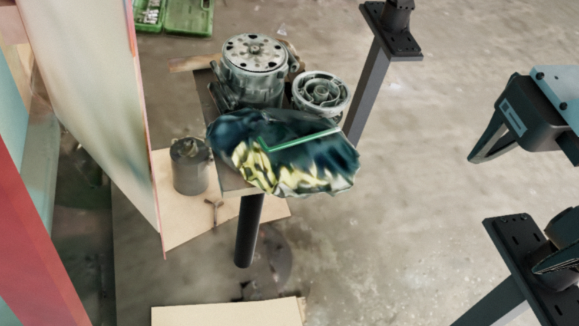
> dist the silver round housing cover at (x=319, y=89) to the green hex key at (x=307, y=138)?
approx. 17.1 centimetres
> I want the depth gap: how far behind the green hex key at (x=307, y=138) is the silver round housing cover at (x=319, y=89)?
approx. 13.7 centimetres
> I'd like the distance from the camera to the point at (x=221, y=90).
approx. 75.2 centimetres
